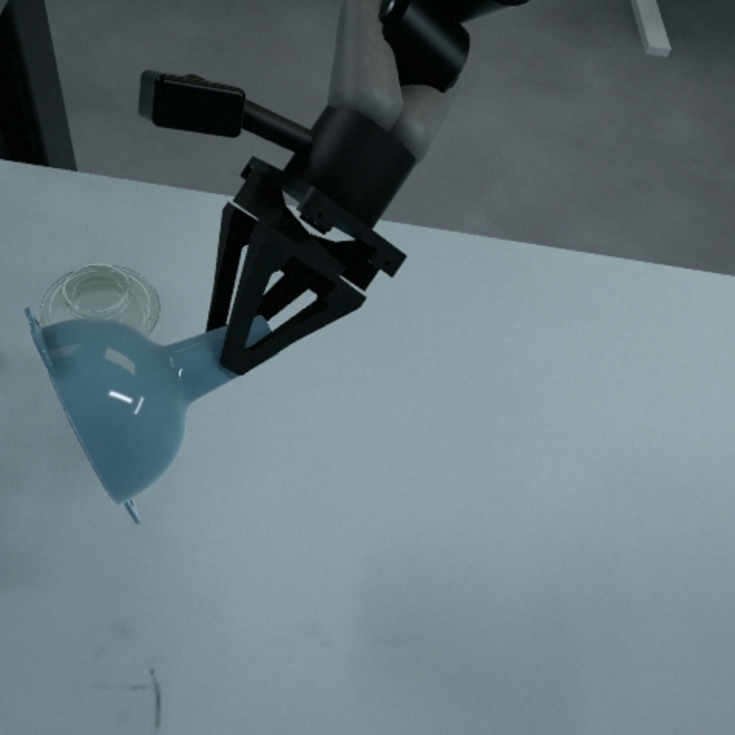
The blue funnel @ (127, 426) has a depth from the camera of 38 centimetres.
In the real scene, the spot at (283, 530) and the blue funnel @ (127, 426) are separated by 25 centimetres, point to point.
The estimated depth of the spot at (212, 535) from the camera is 59 centimetres.
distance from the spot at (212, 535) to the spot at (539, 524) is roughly 26 centimetres
